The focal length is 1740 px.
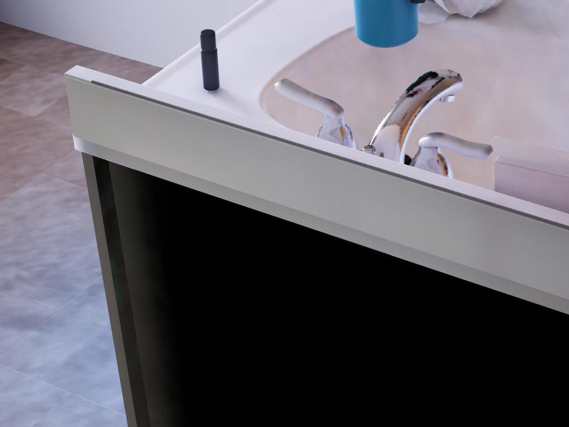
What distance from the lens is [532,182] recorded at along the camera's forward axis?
1.46 m

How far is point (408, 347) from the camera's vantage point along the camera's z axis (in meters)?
1.62

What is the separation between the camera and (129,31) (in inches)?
136.49

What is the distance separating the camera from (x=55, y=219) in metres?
3.03

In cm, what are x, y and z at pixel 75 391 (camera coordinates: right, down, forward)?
(-31.5, 26.8, 262.7)

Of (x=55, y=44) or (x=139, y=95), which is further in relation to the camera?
(x=55, y=44)

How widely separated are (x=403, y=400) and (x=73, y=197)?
4.999 ft

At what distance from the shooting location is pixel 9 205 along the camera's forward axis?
10.091 feet

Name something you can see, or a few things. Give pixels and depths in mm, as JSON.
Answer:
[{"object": "small black cylinder", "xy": [210, 46], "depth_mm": 1733}, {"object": "faucet", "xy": [400, 123], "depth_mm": 1569}]

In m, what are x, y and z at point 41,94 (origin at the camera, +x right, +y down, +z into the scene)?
(-0.476, -0.233, 3.409)

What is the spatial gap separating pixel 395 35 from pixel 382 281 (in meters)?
0.28

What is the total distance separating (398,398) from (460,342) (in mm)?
117

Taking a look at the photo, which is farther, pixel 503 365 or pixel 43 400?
pixel 43 400

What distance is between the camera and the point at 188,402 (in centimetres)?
185.7

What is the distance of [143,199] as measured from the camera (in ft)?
5.68

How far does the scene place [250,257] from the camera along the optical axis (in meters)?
1.68

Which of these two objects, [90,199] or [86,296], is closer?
[90,199]

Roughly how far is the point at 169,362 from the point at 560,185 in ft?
1.84
